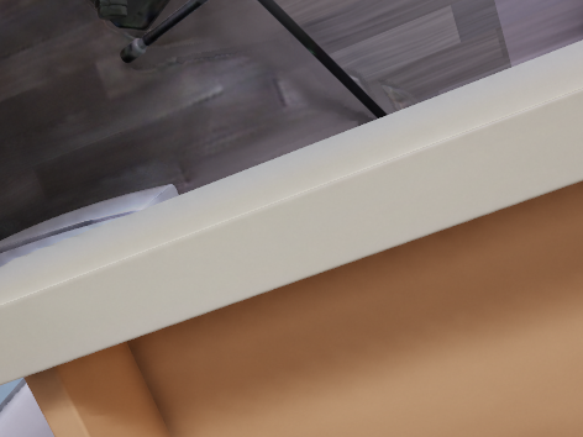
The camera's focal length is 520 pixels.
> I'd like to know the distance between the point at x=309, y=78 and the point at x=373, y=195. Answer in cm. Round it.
87 centimetres
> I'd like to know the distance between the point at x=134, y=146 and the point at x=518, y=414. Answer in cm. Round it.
87 centimetres
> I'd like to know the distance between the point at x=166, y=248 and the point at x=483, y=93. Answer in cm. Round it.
11 centimetres
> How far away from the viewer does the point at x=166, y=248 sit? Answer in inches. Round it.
4 inches
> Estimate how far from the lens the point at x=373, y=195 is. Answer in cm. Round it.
11 centimetres
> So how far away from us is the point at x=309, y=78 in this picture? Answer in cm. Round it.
95 centimetres
